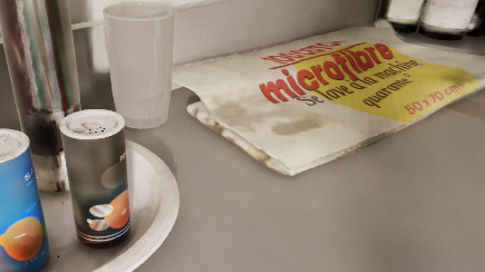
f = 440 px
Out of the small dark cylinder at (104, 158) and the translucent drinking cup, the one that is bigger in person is the translucent drinking cup.
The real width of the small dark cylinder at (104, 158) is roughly 39 millimeters.
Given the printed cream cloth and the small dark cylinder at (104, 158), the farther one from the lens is the printed cream cloth.
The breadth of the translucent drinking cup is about 64 millimeters.
